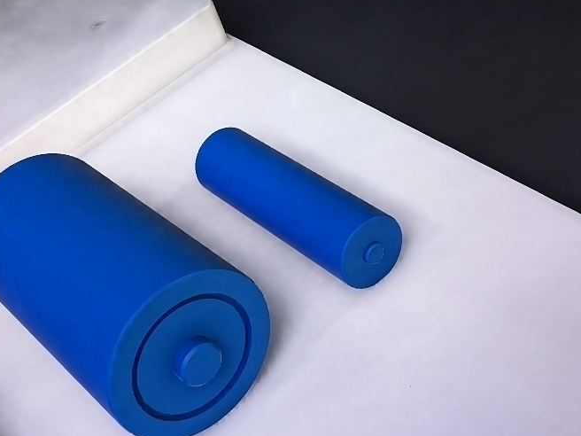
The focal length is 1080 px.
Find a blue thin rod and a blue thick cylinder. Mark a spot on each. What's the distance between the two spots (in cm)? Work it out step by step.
Blue thin rod: pixel (282, 187), depth ~ 20.6 cm
Blue thick cylinder: pixel (58, 214), depth ~ 19.3 cm
Offset across the image ~ 4.2 cm
Depth offset = 20.6 - 19.3 = 1.3 cm
Total distance = sqrt(offset across the image**2 + depth offset**2) = sqrt(4.2**2 + 1.3**2) = 4.4 cm
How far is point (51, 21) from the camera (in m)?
0.292
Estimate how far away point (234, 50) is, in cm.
27.5
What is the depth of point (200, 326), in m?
0.178
